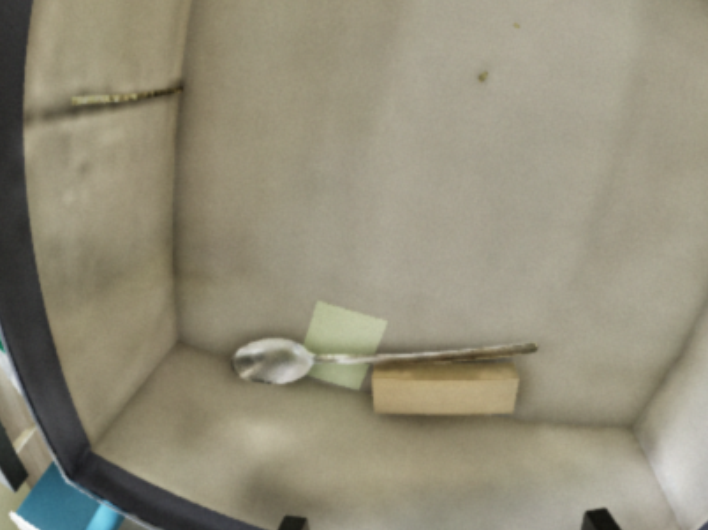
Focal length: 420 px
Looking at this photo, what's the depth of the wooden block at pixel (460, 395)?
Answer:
The photo places the wooden block at pixel (460, 395) at a depth of 8.1 inches.
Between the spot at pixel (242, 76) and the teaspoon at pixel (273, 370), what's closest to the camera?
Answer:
Checking the spot at pixel (242, 76) against the teaspoon at pixel (273, 370), the one with less depth is the spot at pixel (242, 76).
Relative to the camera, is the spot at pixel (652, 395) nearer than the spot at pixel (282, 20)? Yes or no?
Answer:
No
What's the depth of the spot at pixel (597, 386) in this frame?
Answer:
The spot at pixel (597, 386) has a depth from the camera of 8.3 inches.
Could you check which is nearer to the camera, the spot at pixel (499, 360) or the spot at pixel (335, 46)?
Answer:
Of the two, the spot at pixel (499, 360) and the spot at pixel (335, 46), the one nearest the camera is the spot at pixel (335, 46).
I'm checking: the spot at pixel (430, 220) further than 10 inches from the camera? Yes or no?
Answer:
No
